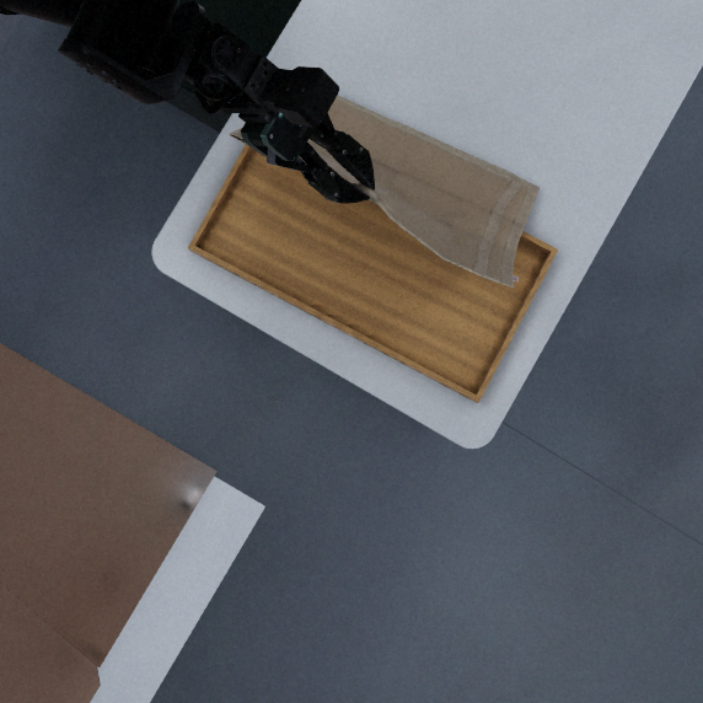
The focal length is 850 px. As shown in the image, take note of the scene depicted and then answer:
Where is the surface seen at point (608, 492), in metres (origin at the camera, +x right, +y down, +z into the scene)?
(0.628, 0.343, 2.050)

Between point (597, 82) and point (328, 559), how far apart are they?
1.235m

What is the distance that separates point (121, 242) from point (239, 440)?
22.16 inches

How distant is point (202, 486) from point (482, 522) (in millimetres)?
680

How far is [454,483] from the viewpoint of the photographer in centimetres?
204.3

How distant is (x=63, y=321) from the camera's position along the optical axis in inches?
80.86

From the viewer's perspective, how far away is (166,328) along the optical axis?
2059 mm

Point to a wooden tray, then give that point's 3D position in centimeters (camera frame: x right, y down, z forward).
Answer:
[515, 326], at (24.4, -3.7, 125.7)

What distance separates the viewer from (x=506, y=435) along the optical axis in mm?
2056

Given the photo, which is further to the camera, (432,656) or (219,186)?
(432,656)

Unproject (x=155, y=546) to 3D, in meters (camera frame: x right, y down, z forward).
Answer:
(-0.465, 0.463, 2.007)

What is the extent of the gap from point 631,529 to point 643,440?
217 millimetres

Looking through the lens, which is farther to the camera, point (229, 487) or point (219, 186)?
point (229, 487)

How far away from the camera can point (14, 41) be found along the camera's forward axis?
211.3 centimetres

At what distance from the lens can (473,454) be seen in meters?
2.050

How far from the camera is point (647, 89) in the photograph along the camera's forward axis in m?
1.317

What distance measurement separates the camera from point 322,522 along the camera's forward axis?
2026 mm
